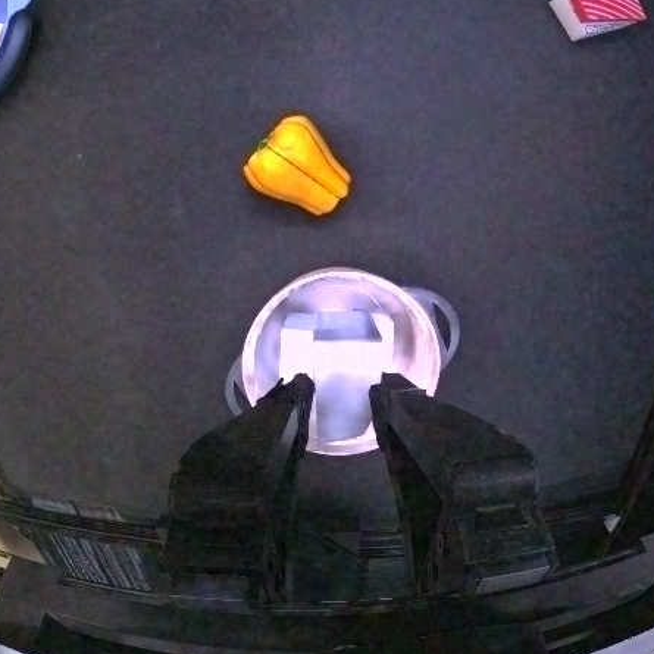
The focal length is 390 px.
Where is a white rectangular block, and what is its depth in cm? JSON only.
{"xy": [344, 340], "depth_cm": 12.1}
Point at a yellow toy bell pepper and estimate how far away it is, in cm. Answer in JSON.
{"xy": [296, 188], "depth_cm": 20.2}
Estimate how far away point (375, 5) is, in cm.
18.2
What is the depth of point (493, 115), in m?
0.21
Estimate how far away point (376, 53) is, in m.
0.20
